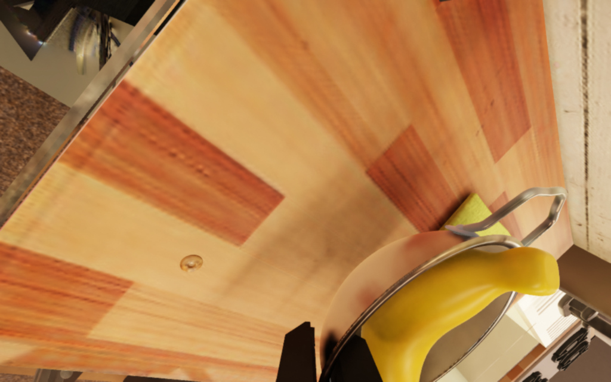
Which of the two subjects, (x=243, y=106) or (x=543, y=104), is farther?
(x=543, y=104)

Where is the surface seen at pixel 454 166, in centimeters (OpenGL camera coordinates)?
(8.0, 1.3, -14.9)

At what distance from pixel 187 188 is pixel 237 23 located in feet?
0.17

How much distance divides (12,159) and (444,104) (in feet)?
2.22

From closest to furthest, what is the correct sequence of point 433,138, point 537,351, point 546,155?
1. point 433,138
2. point 546,155
3. point 537,351

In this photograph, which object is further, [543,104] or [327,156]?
[543,104]

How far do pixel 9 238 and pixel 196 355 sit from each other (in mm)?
92

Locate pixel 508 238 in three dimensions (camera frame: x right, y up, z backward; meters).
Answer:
(0.067, -0.016, -0.092)

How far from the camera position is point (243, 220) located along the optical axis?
11.0 centimetres

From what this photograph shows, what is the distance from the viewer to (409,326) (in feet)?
0.34

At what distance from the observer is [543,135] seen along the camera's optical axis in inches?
6.69

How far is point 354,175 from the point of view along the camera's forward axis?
123 millimetres

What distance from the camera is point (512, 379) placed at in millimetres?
512

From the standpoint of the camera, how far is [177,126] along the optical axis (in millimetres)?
84

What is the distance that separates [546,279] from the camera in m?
0.08

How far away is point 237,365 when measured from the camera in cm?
15.2

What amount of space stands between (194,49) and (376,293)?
0.289 ft
